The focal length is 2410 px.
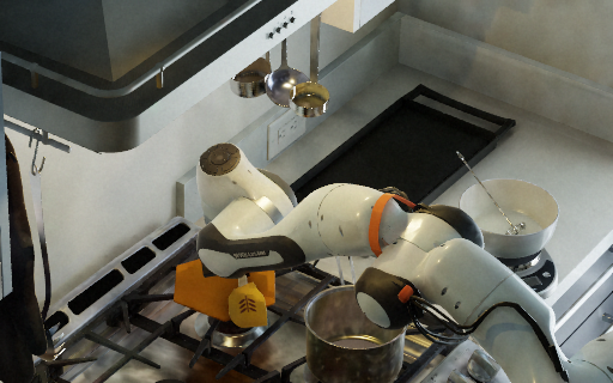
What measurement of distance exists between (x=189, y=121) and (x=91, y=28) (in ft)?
3.332

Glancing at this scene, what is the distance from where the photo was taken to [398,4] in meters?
4.834

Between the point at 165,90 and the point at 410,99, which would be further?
the point at 410,99

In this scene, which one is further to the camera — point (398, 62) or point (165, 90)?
point (398, 62)

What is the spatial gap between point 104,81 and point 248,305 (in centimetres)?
90.1

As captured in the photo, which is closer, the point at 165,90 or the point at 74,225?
the point at 165,90

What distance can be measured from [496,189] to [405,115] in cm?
38.4

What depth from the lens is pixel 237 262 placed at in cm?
380.9

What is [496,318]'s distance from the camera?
3440mm

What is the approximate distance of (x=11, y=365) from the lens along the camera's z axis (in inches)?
137.20

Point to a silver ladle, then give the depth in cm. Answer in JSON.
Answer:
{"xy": [314, 96], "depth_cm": 401.8}

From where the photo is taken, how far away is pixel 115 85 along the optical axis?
10.742 feet

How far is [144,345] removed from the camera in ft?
13.230

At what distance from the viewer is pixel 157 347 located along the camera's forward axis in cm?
414.8

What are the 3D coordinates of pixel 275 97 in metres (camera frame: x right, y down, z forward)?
(-0.051, -0.157, 4.040)

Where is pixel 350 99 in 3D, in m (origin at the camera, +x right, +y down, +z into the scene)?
(0.086, -0.181, 4.758)

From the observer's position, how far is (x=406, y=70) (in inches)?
191.18

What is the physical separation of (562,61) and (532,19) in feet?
0.327
